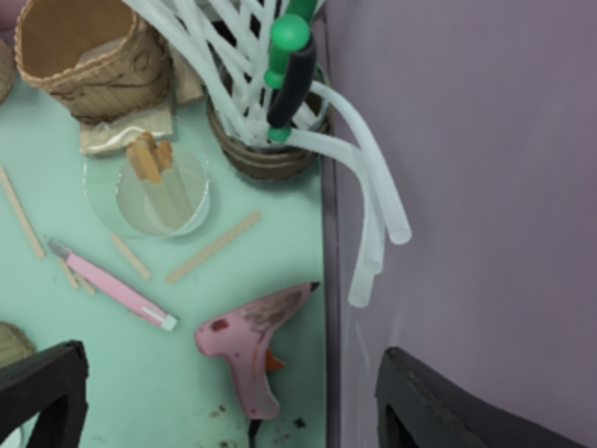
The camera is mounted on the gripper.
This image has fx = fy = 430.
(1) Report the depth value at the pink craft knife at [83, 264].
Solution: 0.378 metres
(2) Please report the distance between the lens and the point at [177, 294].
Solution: 0.393 metres
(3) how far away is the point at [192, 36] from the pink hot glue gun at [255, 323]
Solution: 0.247 metres
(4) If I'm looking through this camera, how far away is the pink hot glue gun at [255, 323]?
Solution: 0.369 metres
